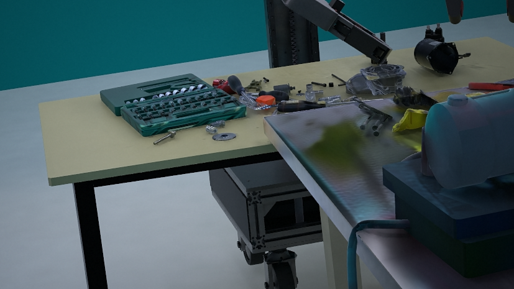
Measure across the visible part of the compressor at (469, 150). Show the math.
True size ≈ 12.3 cm
Opposite edges: (469, 96), (469, 185)
Size in pixels = 185 − 96 = 89 px
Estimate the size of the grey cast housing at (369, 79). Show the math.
True size ≈ 12.0 cm
Opposite edges: (348, 79), (401, 79)
Size in pixels = 401 − 348 = 53 px
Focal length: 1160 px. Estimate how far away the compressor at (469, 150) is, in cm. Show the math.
Depth = focal length × true size ÷ size in pixels = 1160 × 12.3 ÷ 89 = 160.3 cm
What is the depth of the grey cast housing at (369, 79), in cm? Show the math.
Depth = focal length × true size ÷ size in pixels = 1160 × 12.0 ÷ 53 = 262.6 cm
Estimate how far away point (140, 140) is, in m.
2.47
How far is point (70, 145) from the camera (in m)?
2.49
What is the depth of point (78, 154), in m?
2.42
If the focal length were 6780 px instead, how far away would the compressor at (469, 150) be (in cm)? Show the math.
Depth = focal length × true size ÷ size in pixels = 6780 × 12.3 ÷ 89 = 937.0 cm
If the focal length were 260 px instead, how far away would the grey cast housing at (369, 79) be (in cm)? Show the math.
Depth = focal length × true size ÷ size in pixels = 260 × 12.0 ÷ 53 = 58.9 cm
